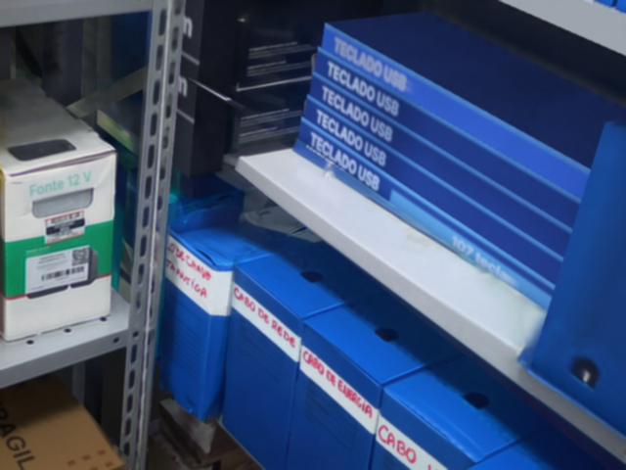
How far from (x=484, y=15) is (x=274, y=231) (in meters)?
0.410

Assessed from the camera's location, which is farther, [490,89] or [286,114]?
[286,114]

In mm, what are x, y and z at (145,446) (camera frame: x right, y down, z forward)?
(-230, 289, 1435)

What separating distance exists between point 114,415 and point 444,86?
1266 mm

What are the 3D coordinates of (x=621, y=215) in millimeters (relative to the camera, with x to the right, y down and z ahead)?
(256, -16, 869)

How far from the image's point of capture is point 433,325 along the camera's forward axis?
1.061 m

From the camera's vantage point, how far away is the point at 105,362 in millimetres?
2056

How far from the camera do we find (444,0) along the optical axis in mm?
1454

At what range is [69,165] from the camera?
1.207 meters

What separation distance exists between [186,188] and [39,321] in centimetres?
24.7

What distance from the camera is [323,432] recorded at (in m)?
1.202

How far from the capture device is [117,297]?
1.378 metres

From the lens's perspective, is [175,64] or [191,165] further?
[191,165]

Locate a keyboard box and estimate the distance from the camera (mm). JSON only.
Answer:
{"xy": [370, 151], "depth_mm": 1250}

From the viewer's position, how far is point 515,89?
1159 mm

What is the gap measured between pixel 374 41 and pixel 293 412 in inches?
17.69

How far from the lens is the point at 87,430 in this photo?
4.462 ft

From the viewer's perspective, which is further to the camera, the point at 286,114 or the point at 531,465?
the point at 286,114

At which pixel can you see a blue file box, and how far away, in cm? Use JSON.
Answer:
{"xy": [264, 360], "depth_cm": 126.7}
